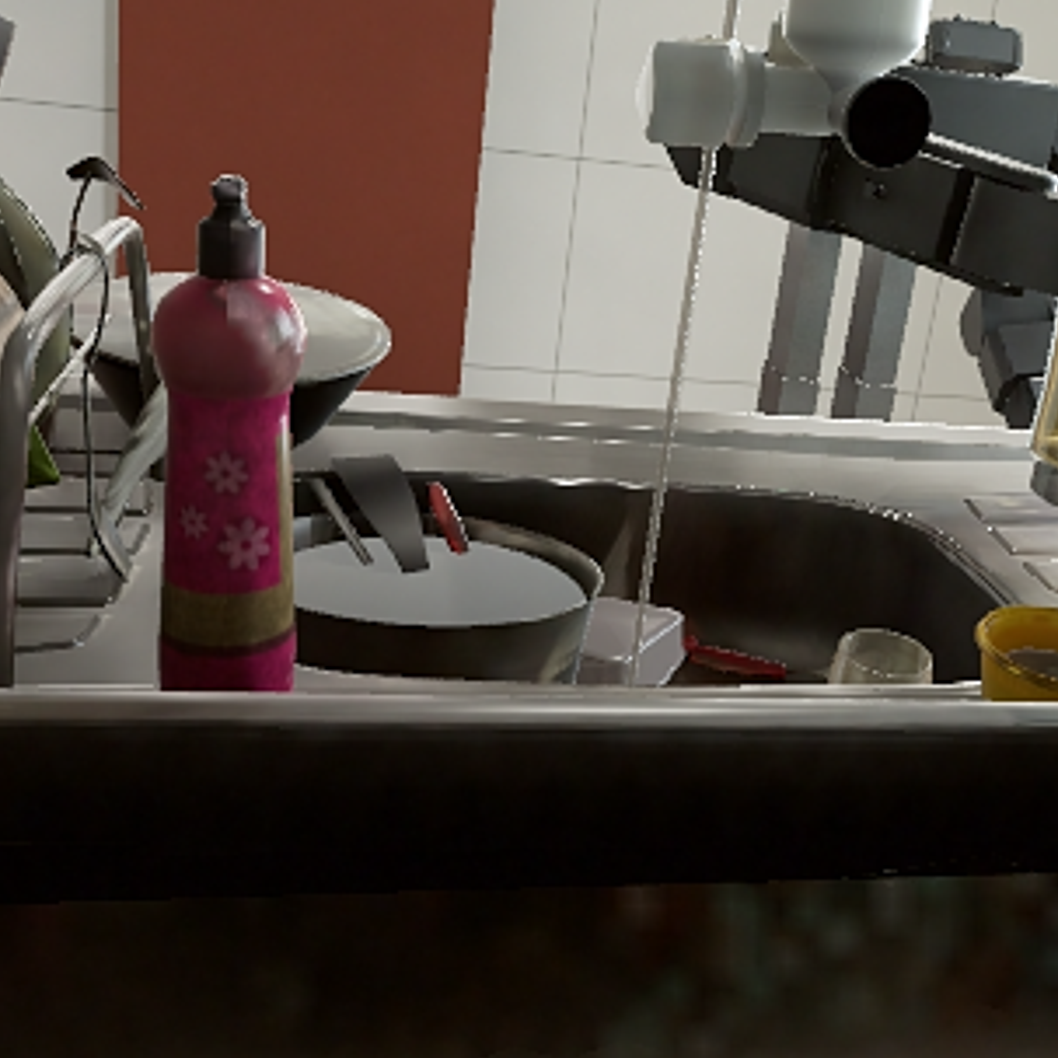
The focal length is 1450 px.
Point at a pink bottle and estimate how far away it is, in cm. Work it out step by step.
Pixel: (232, 549)
Opposite edges: (164, 483), (288, 483)
Size in the image = 288 - 164 = 124 px
True size ≈ 5.5 cm
Distance from the camera = focal length · true size / size in the image = 1450 · 5.5 / 124 = 64.3 cm
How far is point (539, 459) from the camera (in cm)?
118.2
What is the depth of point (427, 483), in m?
1.12
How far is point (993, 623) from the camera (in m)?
0.83
